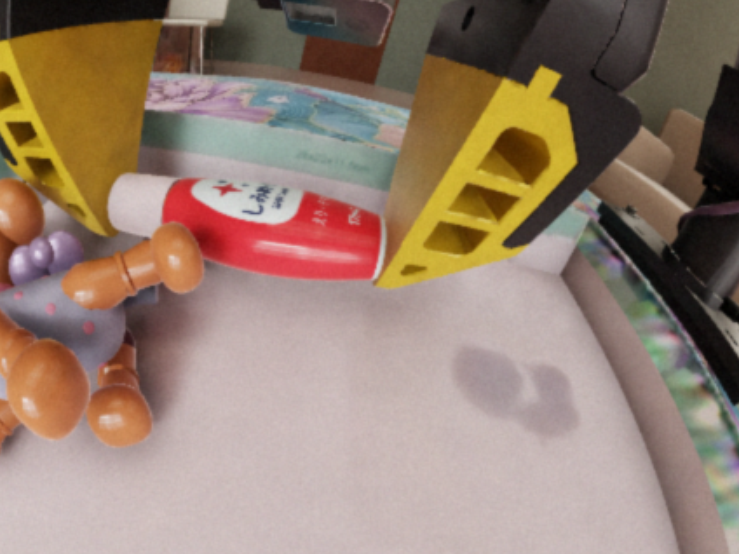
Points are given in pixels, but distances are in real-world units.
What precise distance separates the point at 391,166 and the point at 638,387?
0.395 feet

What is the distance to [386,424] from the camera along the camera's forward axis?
7.2 cm

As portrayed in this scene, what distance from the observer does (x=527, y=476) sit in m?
0.07

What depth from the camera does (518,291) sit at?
0.13 meters

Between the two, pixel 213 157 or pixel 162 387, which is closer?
pixel 162 387

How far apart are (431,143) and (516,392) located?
2.77 inches

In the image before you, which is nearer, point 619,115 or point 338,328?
point 619,115

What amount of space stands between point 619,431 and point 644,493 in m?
0.02

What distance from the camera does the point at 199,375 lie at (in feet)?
0.22

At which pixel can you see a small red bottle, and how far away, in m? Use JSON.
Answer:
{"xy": [250, 230], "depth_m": 0.071}

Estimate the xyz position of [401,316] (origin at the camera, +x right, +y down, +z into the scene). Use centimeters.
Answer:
(0.9, 1.2, 10.0)

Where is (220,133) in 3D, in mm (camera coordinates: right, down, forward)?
(-54, -52, 108)

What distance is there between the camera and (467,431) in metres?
0.07

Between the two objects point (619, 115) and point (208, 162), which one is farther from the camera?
point (208, 162)

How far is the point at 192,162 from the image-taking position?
0.371ft

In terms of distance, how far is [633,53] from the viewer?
0.03 meters

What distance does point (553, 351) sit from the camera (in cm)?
10.4

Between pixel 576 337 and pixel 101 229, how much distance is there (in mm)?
160
